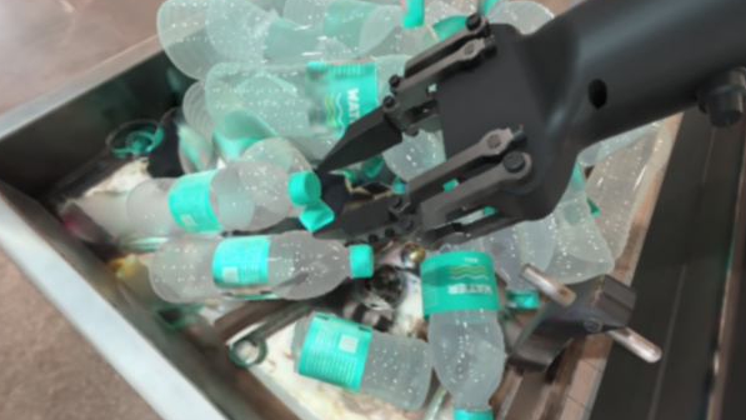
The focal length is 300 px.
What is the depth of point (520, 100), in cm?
11.1
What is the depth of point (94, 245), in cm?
34.4
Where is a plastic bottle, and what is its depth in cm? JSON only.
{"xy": [324, 13], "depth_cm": 25.2}
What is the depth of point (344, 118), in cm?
27.9
